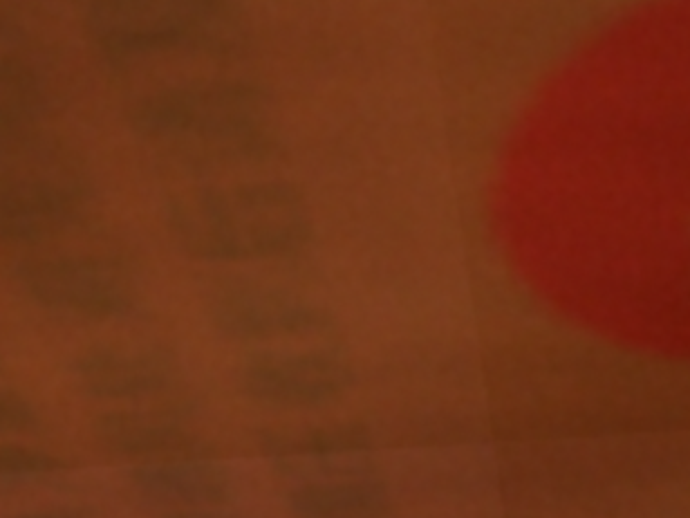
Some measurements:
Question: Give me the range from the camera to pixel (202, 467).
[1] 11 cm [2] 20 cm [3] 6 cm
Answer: [1]

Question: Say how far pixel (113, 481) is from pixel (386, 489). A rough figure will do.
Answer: 2 cm

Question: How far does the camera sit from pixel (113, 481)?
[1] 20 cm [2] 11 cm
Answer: [2]

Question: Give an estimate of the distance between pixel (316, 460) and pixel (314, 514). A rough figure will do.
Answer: 1 cm

